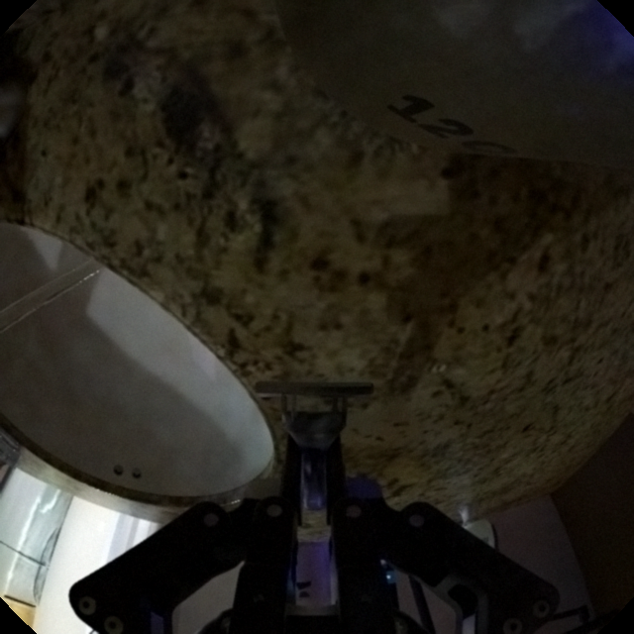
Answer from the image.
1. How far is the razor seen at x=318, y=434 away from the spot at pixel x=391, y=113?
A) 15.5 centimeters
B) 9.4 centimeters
B
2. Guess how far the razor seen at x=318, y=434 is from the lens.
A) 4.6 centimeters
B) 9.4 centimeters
B
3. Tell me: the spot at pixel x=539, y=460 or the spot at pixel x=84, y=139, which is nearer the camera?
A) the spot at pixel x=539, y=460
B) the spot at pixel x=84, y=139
B
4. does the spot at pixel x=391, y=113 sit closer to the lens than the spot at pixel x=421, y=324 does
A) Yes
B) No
A
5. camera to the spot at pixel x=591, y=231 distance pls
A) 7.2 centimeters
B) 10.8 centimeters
B
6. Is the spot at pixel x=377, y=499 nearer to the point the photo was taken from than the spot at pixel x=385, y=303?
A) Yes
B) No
A
